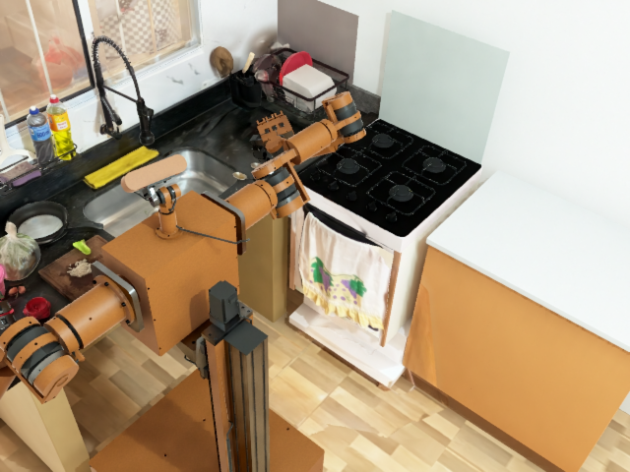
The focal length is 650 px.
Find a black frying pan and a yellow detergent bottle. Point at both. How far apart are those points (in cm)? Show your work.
Black frying pan: at (32, 221), depth ~ 231.9 cm
Yellow detergent bottle: at (55, 117), depth ~ 216.7 cm
Offset across the image ~ 37.2 cm
Depth offset = 231.9 - 216.7 = 15.2 cm
Straight-line distance = sqrt(offset across the image**2 + depth offset**2) = sqrt(37.2**2 + 15.2**2) = 40.2 cm
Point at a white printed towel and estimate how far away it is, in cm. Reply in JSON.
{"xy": [323, 261], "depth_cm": 260.3}
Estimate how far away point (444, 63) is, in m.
2.507
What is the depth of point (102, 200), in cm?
249.2
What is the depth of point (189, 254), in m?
1.582
